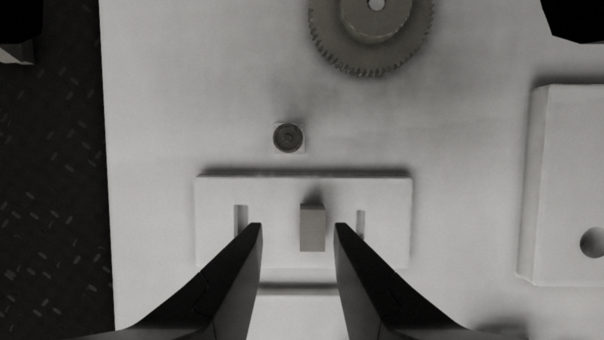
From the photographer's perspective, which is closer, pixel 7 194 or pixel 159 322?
pixel 159 322

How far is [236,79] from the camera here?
0.17 m

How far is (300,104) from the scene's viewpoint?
0.17m

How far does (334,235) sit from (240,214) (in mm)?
78

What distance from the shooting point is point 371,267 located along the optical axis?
0.09m

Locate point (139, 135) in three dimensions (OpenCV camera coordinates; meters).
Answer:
(-0.089, -0.019, 0.172)

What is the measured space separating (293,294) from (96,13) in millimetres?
188

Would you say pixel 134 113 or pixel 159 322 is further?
pixel 134 113

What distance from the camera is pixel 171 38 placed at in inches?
6.59

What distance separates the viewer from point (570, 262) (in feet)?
0.55

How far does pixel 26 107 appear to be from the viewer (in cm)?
17.6

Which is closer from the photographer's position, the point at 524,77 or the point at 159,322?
the point at 159,322

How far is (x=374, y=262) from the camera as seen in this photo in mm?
90

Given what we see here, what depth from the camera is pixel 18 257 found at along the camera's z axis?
0.18 meters

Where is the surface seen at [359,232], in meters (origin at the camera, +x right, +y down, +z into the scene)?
(0.032, 0.035, 0.174)

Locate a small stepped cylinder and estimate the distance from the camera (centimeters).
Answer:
(284, 138), 13.9 centimeters

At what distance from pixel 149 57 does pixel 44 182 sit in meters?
0.10

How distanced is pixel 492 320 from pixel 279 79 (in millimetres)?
184

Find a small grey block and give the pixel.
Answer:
[316, 217]
